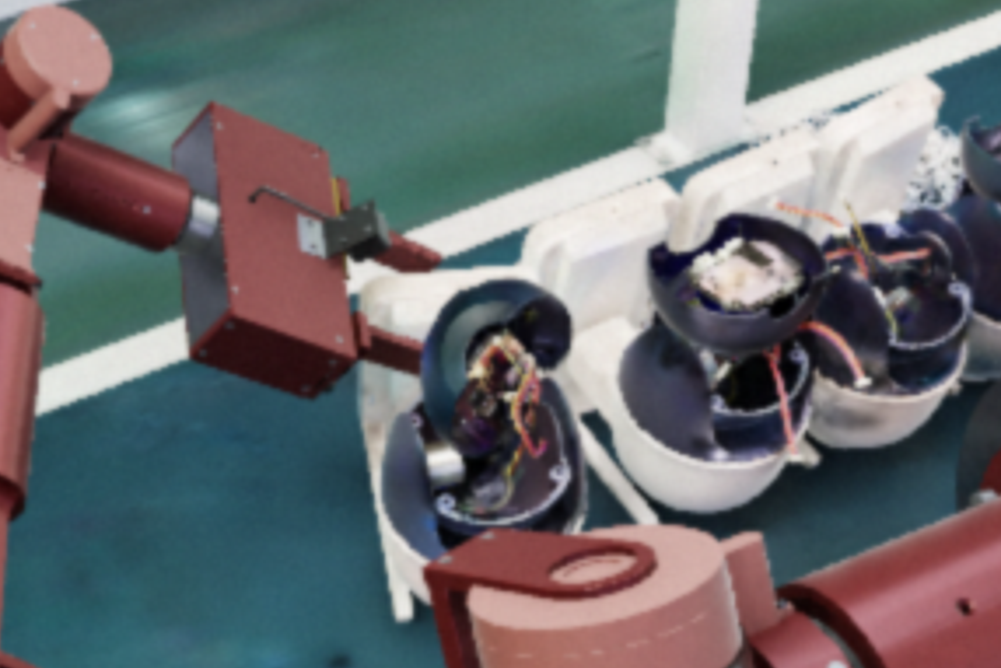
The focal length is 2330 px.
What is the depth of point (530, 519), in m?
1.284
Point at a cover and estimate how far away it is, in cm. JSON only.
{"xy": [470, 372], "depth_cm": 126.7}
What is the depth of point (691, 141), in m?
1.769
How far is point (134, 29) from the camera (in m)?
1.906
